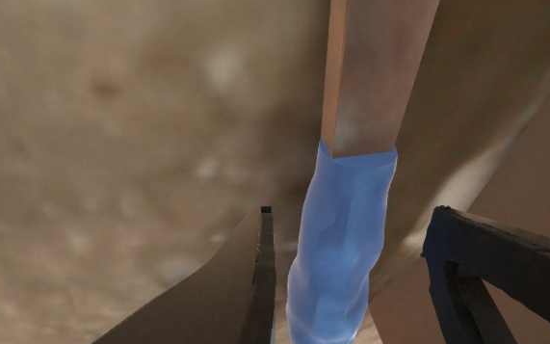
Prompt: Determine whether the chisel located at 362,70 is located at a distance greater than 2 cm from the camera.
Response: yep

Prompt: Determine whether pixel 317,200 is located at a distance greater than 20 cm from the camera.
Response: nope

Prompt: Determine whether pixel 544,229 is located at a distance greater than 4 cm from the camera.
Response: yep

